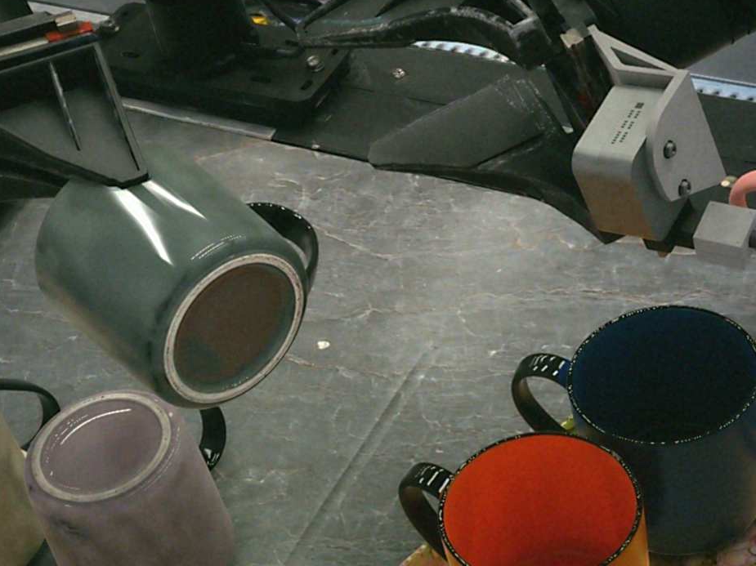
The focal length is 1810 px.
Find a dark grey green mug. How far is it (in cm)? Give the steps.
Position in the image: (140, 283)
Edge pixels: (47, 209), (294, 340)
Size in the image = sqrt((294 - 47)^2 + (340 - 209)^2) = 280 px
True size ≈ 11.9 cm
Distance = focal length * true size / size in the image = 1810 * 11.9 / 280 = 76.9 cm
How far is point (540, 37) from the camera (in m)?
0.649
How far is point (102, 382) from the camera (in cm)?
104.3
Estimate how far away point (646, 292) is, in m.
1.003
